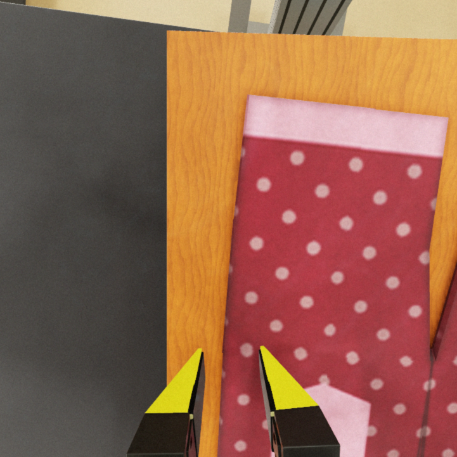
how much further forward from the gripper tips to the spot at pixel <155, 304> The spot at pixel <155, 304> lies ahead of the gripper tips, along the gripper axis, by 9.4 cm.
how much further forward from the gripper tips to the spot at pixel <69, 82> The spot at pixel <69, 82> lies ahead of the gripper tips, along the gripper axis, by 9.5 cm.
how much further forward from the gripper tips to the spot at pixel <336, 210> The spot at pixel <336, 210> lies ahead of the gripper tips, along the gripper axis, by 1.3 cm.
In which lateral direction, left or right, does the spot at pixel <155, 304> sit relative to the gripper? Relative to my fingers, the spot at pixel <155, 304> is on my left.
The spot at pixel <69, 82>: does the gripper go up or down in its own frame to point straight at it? For pointing at the spot at pixel <69, 82>, the required vertical shift in the gripper's frame is up.
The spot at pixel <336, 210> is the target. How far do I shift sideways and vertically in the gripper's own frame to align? The sideways and vertical offset from the gripper's axis to the spot at pixel <336, 210> is 6.5 cm to the right and 9.3 cm up.
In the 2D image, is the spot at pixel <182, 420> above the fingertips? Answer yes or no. No.
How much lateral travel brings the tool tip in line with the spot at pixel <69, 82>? The lateral offset of the spot at pixel <69, 82> from the gripper fingertips is 16.1 cm to the left.
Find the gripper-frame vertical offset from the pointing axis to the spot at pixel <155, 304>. The gripper's vertical error to the spot at pixel <155, 304>, expressed in its own frame, is 1.9 cm down.
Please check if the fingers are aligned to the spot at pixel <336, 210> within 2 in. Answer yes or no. No.
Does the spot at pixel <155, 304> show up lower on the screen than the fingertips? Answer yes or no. No.
